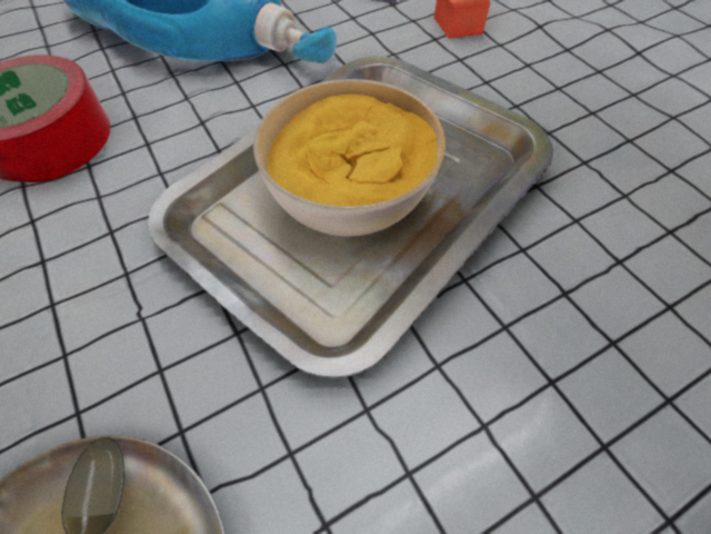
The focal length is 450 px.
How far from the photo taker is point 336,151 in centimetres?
29.1

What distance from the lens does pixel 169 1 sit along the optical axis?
397mm

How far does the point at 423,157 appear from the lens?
0.28 m

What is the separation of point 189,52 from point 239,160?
133 mm

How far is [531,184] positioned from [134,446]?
0.929 feet

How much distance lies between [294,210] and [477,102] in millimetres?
185

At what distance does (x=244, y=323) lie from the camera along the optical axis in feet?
0.82

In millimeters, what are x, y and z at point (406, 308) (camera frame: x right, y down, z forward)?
(28, 23, 257)

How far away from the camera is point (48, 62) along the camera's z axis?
0.34 meters

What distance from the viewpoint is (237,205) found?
0.32m

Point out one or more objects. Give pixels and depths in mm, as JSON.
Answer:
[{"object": "red tape roll", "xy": [0, 118], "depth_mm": 349}, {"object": "clear spoon", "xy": [90, 474], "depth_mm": 216}]

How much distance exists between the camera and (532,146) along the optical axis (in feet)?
1.08

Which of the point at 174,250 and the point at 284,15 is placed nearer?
the point at 174,250

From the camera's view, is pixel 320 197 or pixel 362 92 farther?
pixel 362 92

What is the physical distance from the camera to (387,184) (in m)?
0.27

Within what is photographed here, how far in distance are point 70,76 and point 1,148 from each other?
0.08 meters

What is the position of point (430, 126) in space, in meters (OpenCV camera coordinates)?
(0.047, -0.089, 0.289)
